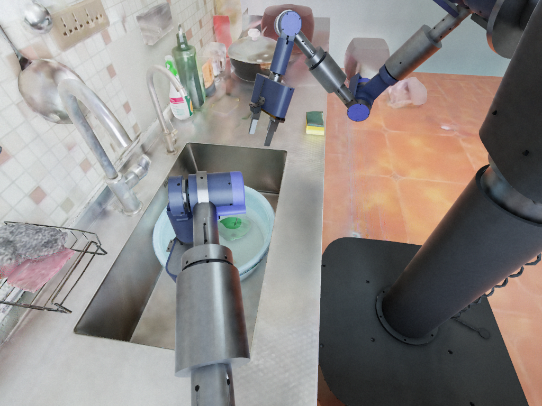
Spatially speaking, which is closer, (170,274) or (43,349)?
(170,274)

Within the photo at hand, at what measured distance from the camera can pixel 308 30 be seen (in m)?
1.406

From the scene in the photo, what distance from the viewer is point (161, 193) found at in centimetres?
80.0

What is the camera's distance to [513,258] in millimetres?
476

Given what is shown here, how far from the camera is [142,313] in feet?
2.448

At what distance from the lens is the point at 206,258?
0.974 ft

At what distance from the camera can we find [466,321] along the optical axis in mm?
875

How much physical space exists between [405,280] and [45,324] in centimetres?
83.7

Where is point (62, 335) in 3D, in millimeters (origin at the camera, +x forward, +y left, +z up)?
(520, 402, -257)

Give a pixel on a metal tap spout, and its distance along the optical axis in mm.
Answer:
(130, 204), 699 mm

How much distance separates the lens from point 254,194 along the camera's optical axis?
86.9cm

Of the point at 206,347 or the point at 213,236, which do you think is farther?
the point at 213,236

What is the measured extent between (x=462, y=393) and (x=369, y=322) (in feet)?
0.932

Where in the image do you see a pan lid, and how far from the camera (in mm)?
(264,49), 1152 mm

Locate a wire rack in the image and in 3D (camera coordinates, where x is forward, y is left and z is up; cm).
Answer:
(66,310), at (42.2, 32.0, -16.9)

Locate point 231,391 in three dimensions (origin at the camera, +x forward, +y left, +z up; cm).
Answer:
(23.8, 3.5, -16.7)

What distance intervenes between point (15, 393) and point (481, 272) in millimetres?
871

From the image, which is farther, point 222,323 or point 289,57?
point 289,57

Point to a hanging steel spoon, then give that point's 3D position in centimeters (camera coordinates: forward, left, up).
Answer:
(40, 20), at (49.1, 42.0, 33.2)

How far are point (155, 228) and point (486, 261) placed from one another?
0.784 meters

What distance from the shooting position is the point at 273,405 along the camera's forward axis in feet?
1.457
